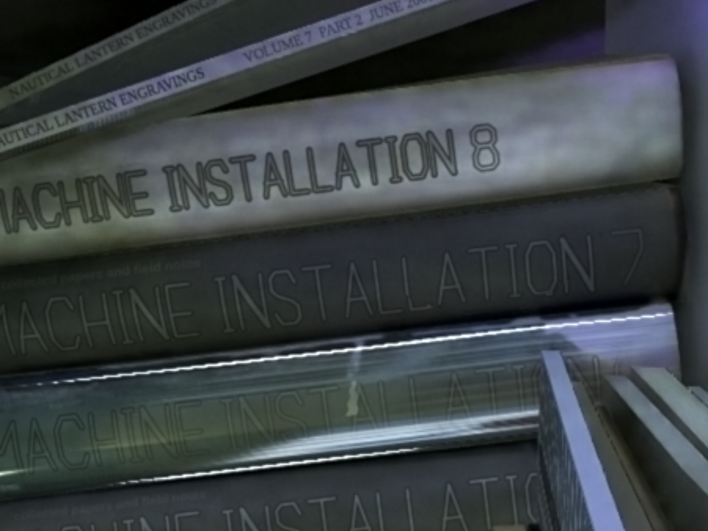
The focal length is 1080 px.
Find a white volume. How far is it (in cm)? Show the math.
Location: (462, 161)
Edge pixels: (302, 100), (318, 224)
Size in pixels = √((318 - 302)² + (224 - 100)²) = 125 px
Physical size ≈ 4.2 cm
Distance from the camera = focal length × physical size / size in pixels = 1080 × 4.2 / 125 = 36.3 cm
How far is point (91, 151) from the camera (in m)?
0.363
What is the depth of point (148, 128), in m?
0.363
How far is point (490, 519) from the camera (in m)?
0.376
